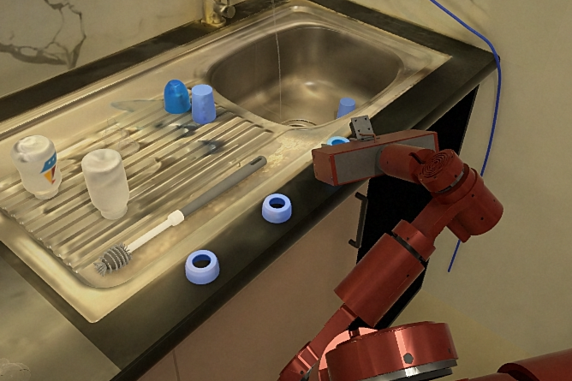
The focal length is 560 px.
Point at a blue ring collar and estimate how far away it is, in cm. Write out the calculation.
Pixel: (212, 269)
Opposite edges: (184, 267), (218, 267)
Apparent size = 218 - 184 = 34 px
Actual size ≈ 4.4 cm
Distance = focal length * actual size / apparent size = 560 * 4.4 / 34 = 72.5 cm
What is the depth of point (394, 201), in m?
1.714
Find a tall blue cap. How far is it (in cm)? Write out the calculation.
Pixel: (202, 104)
Opposite edges: (203, 84), (203, 123)
Apparent size = 123 - 84 = 39 px
Actual size ≈ 7.0 cm
Distance = focal length * actual size / apparent size = 560 * 7.0 / 39 = 100.5 cm
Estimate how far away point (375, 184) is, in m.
1.730
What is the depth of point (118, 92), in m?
1.080
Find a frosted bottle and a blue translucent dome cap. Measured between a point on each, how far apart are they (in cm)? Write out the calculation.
Frosted bottle: pixel (104, 181), depth ≈ 76.1 cm
Blue translucent dome cap: pixel (175, 98), depth ≈ 101.5 cm
Offset in the image plane ≈ 14.4 cm
Depth offset = 101.5 - 76.1 = 25.4 cm
Distance = sqrt(offset in the image plane^2 + depth offset^2) = sqrt(14.4^2 + 25.4^2) = 29.2 cm
